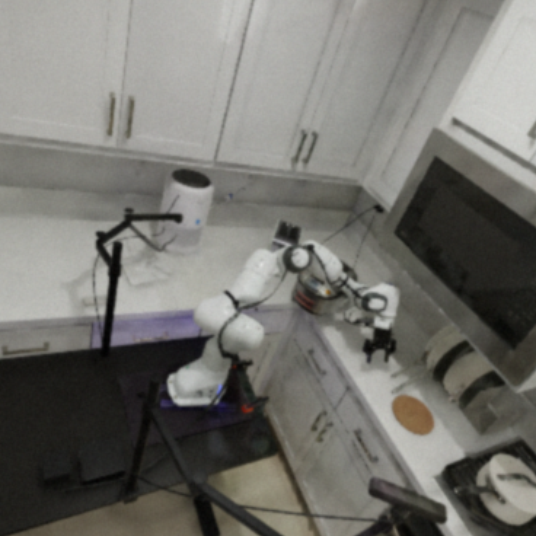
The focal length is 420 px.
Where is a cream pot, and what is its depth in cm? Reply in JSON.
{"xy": [503, 507], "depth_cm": 138.1}
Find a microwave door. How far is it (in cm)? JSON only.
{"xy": [453, 213], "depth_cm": 141.6}
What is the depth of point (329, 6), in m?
1.58
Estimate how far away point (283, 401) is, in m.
2.35
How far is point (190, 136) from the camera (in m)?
1.67
